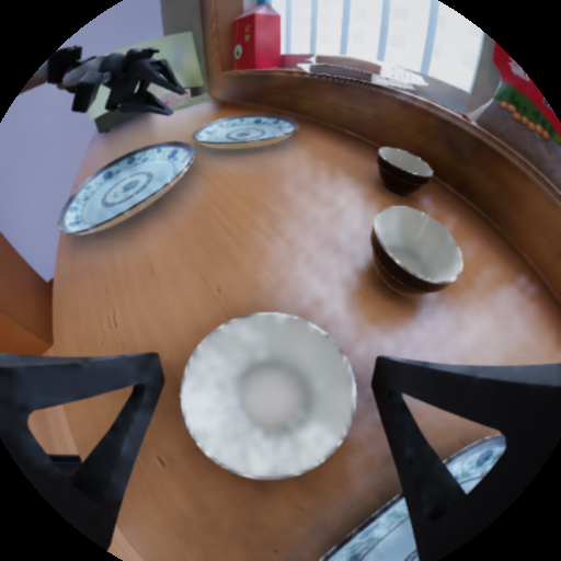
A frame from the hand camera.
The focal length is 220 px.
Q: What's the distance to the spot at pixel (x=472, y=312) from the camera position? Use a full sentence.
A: The estimated depth of the spot at pixel (x=472, y=312) from the camera is 12 centimeters.
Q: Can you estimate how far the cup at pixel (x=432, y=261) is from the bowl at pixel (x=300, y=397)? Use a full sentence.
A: The distance separating the bowl at pixel (x=300, y=397) and the cup at pixel (x=432, y=261) is roughly 12 centimeters.
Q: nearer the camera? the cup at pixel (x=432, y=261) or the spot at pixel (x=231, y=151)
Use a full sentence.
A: Comparing the cup at pixel (x=432, y=261) with the spot at pixel (x=231, y=151), the nearer to the camera is the cup at pixel (x=432, y=261).
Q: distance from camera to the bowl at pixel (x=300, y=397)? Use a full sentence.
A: From the viewpoint of this photo, the bowl at pixel (x=300, y=397) is 9 centimeters away.
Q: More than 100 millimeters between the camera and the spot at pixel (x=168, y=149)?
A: yes
